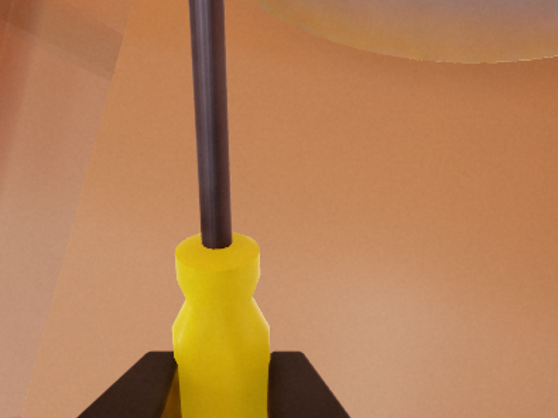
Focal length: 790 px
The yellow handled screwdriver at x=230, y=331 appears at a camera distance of 8.5 cm.
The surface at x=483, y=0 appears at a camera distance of 15.9 cm.
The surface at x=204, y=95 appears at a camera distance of 7.6 cm.
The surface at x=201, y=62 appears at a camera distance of 7.5 cm.
